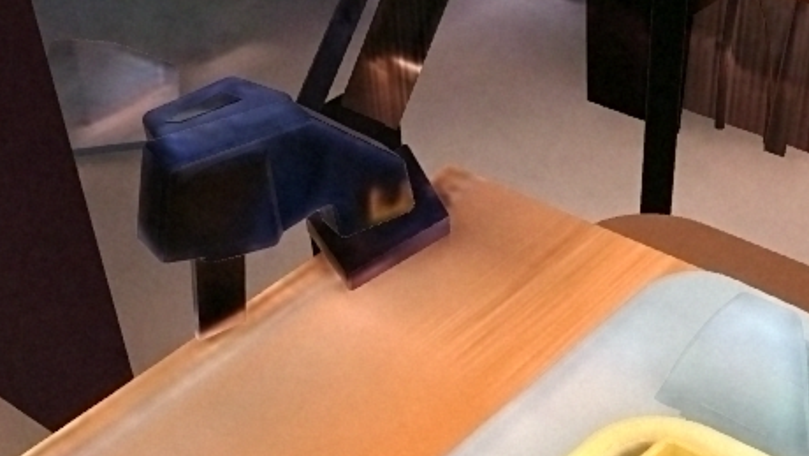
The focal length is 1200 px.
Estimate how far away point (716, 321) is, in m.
0.267
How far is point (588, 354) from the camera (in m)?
0.287
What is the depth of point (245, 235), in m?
0.396
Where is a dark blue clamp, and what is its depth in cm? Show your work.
Position in the image: (276, 155)
Edges: (156, 257), (363, 134)
Span in the image = √((363 − 156)² + (257 − 134)²) = 241 px
Physical span ≈ 8.0 cm
Distance from the camera = focal length × physical span ÷ span in the image = 1200 × 8.0 ÷ 241 = 39.8 cm
